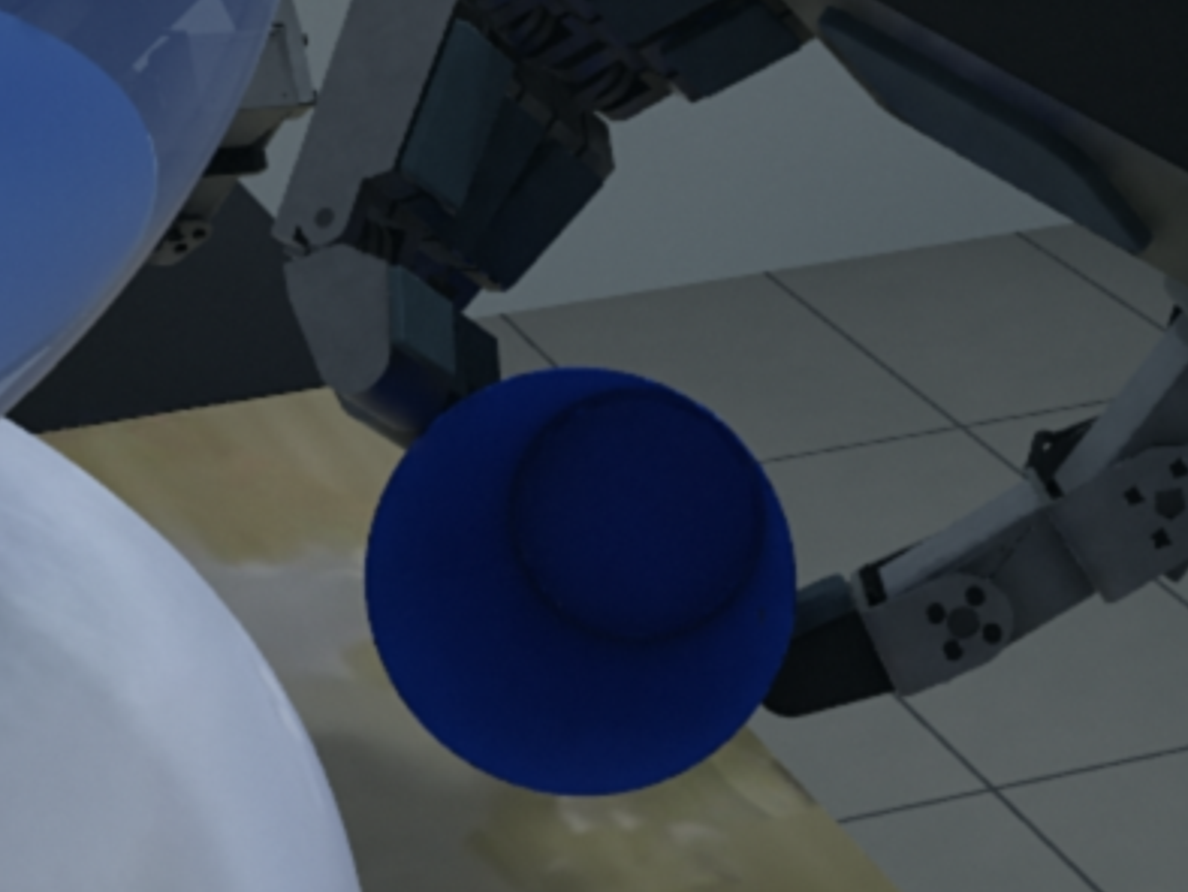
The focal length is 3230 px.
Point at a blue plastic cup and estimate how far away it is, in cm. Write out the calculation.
Pixel: (652, 568)
Endpoints: (365, 581), (795, 581)
Size in pixels = 795 - 365 = 430 px
Actual size ≈ 8.5 cm
Distance = focal length × actual size / size in pixels = 3230 × 8.5 / 430 = 63.8 cm
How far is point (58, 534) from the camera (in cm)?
42.0
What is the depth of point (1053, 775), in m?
2.488
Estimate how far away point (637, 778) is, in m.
0.602
